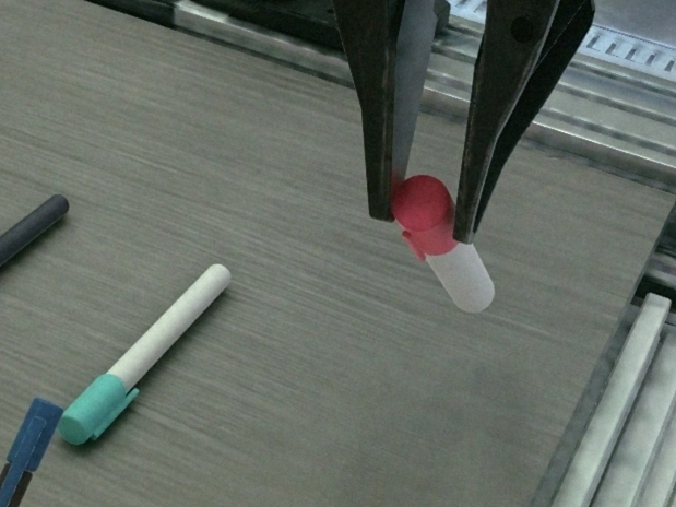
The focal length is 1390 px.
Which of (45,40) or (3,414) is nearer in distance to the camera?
(3,414)

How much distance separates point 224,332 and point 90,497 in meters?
0.098

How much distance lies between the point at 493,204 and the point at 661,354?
0.321ft

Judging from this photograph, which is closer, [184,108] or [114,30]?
[184,108]

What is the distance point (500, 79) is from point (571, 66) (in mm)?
398

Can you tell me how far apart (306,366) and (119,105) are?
0.199 m

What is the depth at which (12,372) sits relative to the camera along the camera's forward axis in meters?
0.492

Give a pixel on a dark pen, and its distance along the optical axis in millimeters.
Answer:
(2, 506), 320 millimeters

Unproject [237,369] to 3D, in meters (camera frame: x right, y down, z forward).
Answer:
(-0.037, 0.042, 0.508)

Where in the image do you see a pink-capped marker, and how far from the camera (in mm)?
(416, 217), 408 mm

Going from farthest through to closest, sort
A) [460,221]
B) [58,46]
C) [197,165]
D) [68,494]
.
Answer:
[58,46], [197,165], [68,494], [460,221]

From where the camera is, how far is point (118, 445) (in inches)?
18.45

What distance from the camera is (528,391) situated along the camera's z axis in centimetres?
51.9

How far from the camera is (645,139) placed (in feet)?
2.254

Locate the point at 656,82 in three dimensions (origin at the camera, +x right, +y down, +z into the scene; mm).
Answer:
(168, -90, 737)

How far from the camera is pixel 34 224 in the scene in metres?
0.551

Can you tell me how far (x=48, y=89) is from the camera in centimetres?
65.6

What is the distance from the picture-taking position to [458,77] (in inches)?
28.14

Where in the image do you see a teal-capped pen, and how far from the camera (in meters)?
[97, 419], 0.465 meters

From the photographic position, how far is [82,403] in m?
0.465
